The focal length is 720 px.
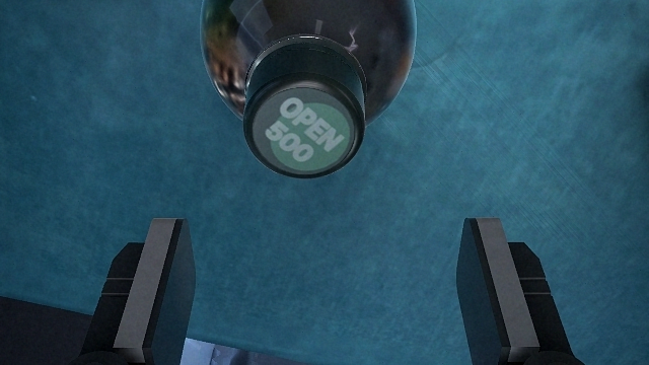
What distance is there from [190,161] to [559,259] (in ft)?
0.77

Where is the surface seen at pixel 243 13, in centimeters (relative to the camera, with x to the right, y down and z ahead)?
(-2.1, -4.4, 18.8)

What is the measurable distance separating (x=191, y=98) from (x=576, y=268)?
26.1 centimetres

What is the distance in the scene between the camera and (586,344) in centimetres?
49.7

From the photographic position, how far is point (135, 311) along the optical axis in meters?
0.13

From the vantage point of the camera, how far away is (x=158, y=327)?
0.13 m

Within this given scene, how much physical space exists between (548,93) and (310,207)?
0.15 metres

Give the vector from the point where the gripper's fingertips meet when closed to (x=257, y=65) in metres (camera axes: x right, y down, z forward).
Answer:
(-0.017, -0.045, 0.024)

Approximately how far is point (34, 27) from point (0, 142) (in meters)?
0.08

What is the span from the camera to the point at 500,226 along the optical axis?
149 millimetres

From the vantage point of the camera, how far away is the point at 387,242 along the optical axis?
44.4 cm

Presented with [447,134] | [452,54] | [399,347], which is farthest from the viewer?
[399,347]

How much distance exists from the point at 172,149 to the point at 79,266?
0.372 ft

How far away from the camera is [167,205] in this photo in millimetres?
429

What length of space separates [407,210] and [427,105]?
0.07 metres

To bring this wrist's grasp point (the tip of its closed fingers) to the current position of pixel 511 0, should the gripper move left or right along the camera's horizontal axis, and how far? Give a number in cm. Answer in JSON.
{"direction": "right", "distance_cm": 9.2}

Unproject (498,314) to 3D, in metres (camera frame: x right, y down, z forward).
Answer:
(0.031, 0.024, 0.130)

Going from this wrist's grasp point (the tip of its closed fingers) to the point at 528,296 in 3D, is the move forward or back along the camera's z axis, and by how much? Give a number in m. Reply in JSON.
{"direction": "back", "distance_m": 0.020}

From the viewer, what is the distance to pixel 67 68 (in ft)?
1.24

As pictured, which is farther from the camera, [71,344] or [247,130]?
[71,344]

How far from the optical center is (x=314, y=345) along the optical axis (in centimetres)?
49.9

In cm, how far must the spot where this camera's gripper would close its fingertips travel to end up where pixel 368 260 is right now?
29.7

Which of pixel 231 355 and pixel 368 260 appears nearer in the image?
pixel 368 260

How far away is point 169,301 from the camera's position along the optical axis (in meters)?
0.14

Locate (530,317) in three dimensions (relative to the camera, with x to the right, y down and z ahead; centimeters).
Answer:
(3.7, 2.4, 12.9)

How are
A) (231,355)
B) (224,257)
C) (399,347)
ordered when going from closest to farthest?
(224,257), (399,347), (231,355)

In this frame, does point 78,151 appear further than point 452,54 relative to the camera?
Yes
